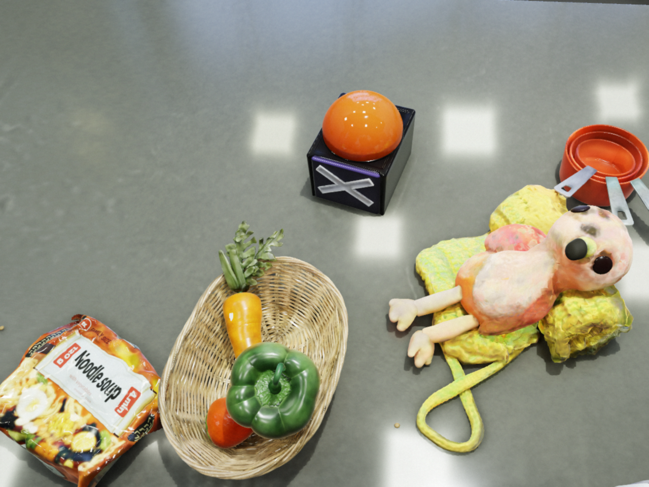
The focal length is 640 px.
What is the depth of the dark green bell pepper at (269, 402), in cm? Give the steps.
Physical span ≈ 7.8 cm
Opposite edges: (261, 437), (283, 345)
Span in the image = √((283 - 261)² + (437 - 345)²) = 95 px
Depth = focal length × physical span / span in the image = 640 × 7.8 / 95 = 52.5 cm
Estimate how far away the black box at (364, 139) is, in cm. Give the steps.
Physical span ≈ 13.6 cm
Opposite edges: (337, 202), (384, 95)
Span in the image = √((384 - 337)² + (202 - 95)²) = 117 px
Depth = focal length × physical span / span in the image = 640 × 13.6 / 117 = 74.4 cm
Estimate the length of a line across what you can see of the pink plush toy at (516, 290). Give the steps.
Physical span ≈ 10.1 cm
Opposite edges: (489, 234), (532, 323)
Span in the image = √((532 - 489)² + (323 - 234)²) = 99 px
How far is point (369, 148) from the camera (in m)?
0.693
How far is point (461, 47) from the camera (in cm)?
91.5
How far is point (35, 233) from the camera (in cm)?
76.8
